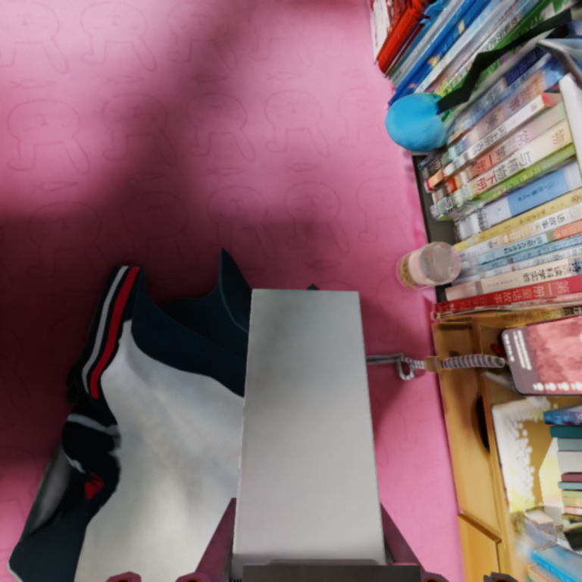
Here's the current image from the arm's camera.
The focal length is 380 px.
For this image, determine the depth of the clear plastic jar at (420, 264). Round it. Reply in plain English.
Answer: The clear plastic jar at (420, 264) sits 47 cm from the camera.
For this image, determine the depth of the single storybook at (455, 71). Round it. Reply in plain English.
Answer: The single storybook at (455, 71) sits 44 cm from the camera.
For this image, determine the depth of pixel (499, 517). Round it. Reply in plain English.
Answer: Pixel (499, 517) sits 42 cm from the camera.
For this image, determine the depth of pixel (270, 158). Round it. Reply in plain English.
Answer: Pixel (270, 158) sits 50 cm from the camera.
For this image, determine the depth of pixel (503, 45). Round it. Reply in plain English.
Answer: Pixel (503, 45) sits 38 cm from the camera.
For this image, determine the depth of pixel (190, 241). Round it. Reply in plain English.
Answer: Pixel (190, 241) sits 47 cm from the camera.
